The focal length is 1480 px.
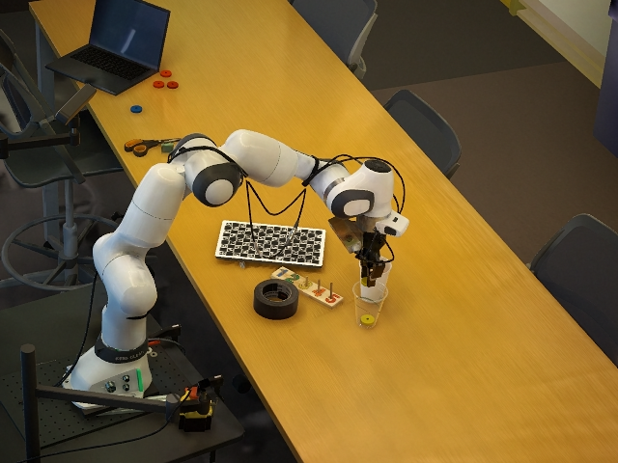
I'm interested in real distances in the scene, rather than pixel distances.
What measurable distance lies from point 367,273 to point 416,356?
0.253 meters

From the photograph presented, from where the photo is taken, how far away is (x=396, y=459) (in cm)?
351.5

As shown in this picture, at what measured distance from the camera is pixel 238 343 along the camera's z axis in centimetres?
383.0

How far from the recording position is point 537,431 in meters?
3.630

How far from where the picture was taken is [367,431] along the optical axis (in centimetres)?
358.8

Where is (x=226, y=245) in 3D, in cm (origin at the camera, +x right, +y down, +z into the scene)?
(-23.2, 3.9, 415.8)

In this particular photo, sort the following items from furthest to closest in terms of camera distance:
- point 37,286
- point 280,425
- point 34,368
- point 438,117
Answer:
point 37,286 → point 438,117 → point 280,425 → point 34,368

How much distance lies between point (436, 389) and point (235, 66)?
68.22 inches

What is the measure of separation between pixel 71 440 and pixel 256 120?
1.512m

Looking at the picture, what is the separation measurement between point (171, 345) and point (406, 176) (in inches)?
40.54

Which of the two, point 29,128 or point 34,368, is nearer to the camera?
point 34,368

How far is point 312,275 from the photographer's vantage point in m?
4.096

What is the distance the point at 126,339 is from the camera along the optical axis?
3.596 meters

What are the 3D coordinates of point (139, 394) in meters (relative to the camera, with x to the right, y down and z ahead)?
(-0.422, 0.406, 3.683)

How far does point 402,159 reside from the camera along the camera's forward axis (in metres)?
4.628

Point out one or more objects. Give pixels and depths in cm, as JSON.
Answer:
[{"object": "wooden number puzzle", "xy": [320, 294], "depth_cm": 400.8}, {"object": "black tape roll", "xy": [260, 294], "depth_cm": 392.9}, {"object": "scissors", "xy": [151, 144], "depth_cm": 458.2}, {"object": "clear plastic cup", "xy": [377, 296], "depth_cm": 392.4}, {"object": "laptop", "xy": [110, 67], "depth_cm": 496.0}]

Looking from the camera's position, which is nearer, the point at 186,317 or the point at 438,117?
the point at 438,117

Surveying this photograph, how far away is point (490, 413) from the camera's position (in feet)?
12.052
